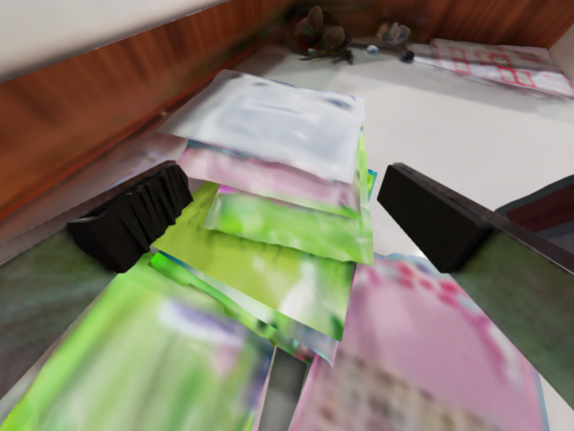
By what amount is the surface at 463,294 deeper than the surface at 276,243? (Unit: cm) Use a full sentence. Subtracting the depth of the surface at 276,243 from that of the surface at 463,294 gives 2.4 centimetres.
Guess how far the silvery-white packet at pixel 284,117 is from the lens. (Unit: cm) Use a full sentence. The silvery-white packet at pixel 284,117 sits 9.8 centimetres from the camera.
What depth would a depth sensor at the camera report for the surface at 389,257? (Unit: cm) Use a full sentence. The photo places the surface at 389,257 at a depth of 11.8 centimetres.
